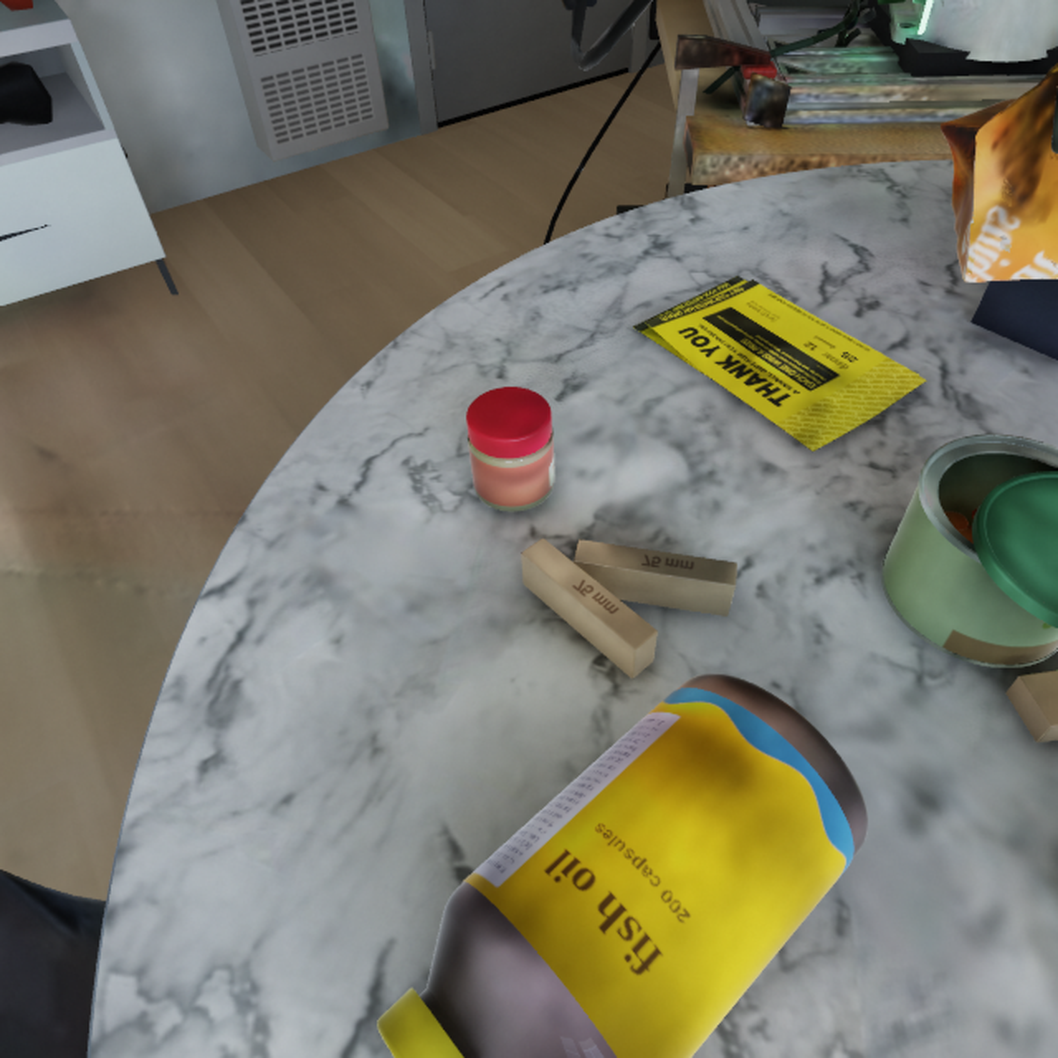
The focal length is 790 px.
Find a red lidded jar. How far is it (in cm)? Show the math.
Pixel: (531, 470)
Endpoints: (473, 476), (553, 468)
Size in the image = √((553 − 473)² + (476 − 468)²) = 80 px
Real size ≈ 4.3 cm
Depth = focal length × real size ÷ size in the image = 790 × 4.3 ÷ 80 = 42.5 cm
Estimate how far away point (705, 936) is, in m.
0.222
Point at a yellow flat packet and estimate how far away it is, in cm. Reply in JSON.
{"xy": [807, 366], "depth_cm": 50.5}
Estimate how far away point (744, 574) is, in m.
0.398
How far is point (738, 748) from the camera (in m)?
0.250
